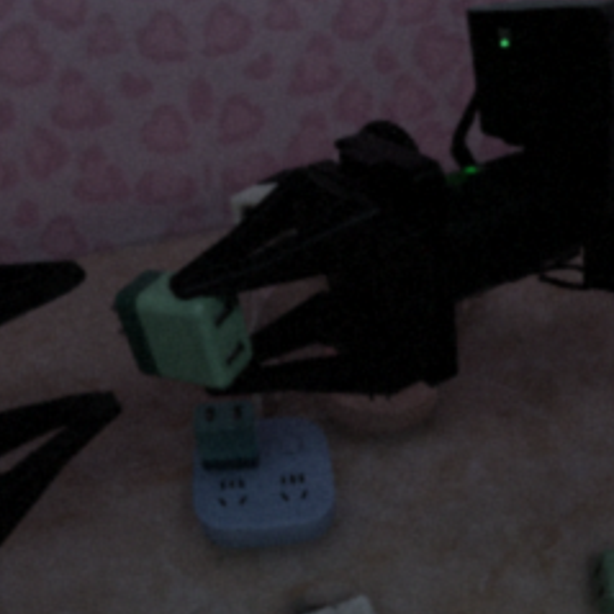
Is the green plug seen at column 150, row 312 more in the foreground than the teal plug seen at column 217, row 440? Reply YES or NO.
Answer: YES.
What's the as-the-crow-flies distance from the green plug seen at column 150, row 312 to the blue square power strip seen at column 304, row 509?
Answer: Roughly 8.7 inches.
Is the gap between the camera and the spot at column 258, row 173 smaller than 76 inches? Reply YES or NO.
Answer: YES.
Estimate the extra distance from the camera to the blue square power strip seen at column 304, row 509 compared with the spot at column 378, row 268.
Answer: Roughly 6.4 inches.
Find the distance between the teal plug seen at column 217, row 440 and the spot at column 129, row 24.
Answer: Roughly 18.5 inches.
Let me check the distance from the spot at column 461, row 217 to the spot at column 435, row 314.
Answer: Roughly 1.6 inches.
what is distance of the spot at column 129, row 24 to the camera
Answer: Roughly 24.7 inches.
